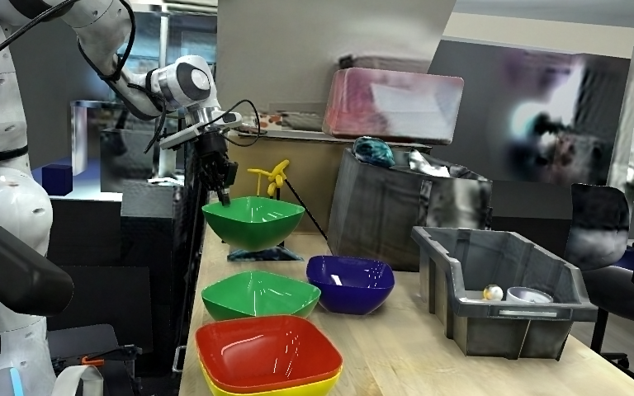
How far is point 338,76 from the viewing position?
1.793 metres

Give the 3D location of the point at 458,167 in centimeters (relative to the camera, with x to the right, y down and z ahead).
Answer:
(42.8, -9.1, 148.7)

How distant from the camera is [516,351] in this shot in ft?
3.053

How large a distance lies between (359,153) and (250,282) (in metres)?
0.577

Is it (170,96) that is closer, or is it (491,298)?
(491,298)

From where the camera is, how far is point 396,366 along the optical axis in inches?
34.73

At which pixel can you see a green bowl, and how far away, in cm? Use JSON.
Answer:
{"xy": [244, 223], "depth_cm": 101.2}

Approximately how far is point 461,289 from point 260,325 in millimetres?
374

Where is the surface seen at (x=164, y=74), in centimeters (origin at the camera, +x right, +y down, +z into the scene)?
(-32.6, -26.4, 105.1)

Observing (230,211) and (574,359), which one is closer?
(574,359)

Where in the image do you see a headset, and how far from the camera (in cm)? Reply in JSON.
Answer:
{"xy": [65, 386], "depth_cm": 68.3}

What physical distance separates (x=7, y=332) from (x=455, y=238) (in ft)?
3.090

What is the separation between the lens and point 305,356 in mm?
797

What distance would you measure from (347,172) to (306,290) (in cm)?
49.7

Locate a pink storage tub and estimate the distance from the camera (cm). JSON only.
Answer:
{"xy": [432, 110], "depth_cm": 173.9}

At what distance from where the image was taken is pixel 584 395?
2.754 feet

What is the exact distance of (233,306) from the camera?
1.003 metres

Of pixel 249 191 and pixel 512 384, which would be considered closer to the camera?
pixel 512 384

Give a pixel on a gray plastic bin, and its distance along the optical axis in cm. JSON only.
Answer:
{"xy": [478, 332], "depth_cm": 91.9}

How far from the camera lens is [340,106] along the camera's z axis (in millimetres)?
1691

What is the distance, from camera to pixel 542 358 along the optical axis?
951 millimetres

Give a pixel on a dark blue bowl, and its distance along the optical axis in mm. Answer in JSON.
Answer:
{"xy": [344, 274], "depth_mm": 1203}
